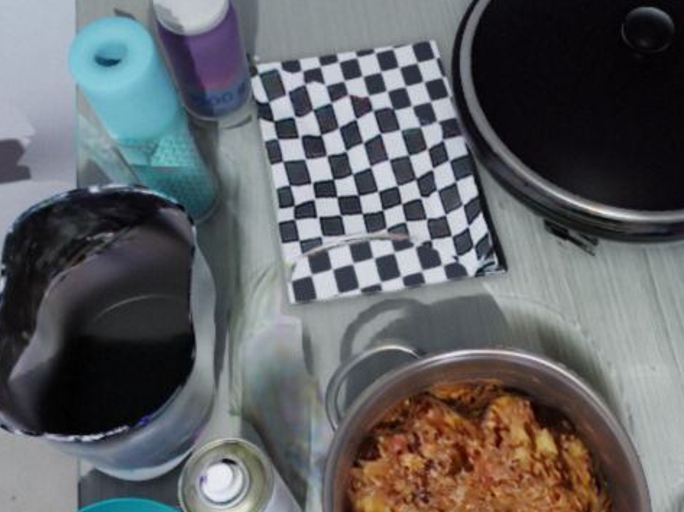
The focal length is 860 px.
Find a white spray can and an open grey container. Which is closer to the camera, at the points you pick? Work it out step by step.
White spray can: pixel (233, 501), depth ≈ 53.4 cm
Open grey container: pixel (70, 366), depth ≈ 79.3 cm
Comparison: 53.4 < 79.3
Closer: white spray can
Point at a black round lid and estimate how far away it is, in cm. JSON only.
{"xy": [593, 114], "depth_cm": 82.8}
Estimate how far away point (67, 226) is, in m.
0.722
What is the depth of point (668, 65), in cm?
84.5
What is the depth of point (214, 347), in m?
0.823
